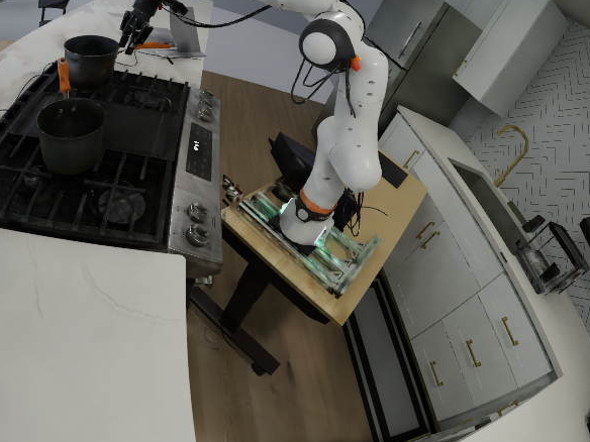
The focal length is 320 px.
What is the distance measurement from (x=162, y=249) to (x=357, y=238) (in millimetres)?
798

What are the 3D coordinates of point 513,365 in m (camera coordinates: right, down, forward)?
(0.977, 0.661, 1.121)

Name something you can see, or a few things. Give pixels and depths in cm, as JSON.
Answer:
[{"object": "metal grate", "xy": [55, 224], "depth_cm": 52.7}, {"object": "range knob", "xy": [199, 239], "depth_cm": 67.3}, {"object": "pot", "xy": [72, 145], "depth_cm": 54.7}]

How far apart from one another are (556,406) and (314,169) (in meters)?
1.195

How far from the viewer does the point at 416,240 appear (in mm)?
1854

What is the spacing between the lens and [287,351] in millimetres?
1567

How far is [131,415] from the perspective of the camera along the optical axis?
400 millimetres

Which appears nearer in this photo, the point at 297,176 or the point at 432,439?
the point at 432,439

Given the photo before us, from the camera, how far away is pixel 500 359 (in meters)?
1.191

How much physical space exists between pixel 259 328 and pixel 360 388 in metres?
0.636

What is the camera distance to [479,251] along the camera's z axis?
1.431 meters

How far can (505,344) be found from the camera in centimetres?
118.9

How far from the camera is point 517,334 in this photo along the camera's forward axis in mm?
1146

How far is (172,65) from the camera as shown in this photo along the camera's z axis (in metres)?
1.198

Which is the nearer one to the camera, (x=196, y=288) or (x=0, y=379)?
(x=0, y=379)

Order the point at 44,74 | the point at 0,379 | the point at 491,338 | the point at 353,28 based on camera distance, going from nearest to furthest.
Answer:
the point at 0,379 → the point at 353,28 → the point at 44,74 → the point at 491,338

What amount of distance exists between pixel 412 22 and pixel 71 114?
215.4 cm

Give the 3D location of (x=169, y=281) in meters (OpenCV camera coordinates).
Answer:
(-0.246, 0.118, 0.593)
